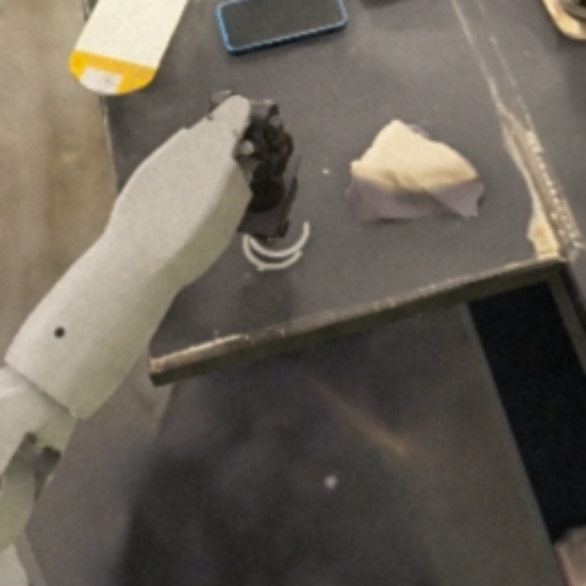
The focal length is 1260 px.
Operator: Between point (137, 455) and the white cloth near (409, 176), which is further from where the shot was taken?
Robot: point (137, 455)
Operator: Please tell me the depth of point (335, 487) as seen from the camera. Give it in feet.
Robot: 8.1
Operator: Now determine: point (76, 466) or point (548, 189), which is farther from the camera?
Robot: point (76, 466)
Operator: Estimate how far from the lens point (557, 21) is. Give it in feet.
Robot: 5.0
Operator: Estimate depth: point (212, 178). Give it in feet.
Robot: 3.8
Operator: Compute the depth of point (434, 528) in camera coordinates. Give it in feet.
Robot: 7.9
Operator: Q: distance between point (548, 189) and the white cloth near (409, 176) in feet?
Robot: 0.5
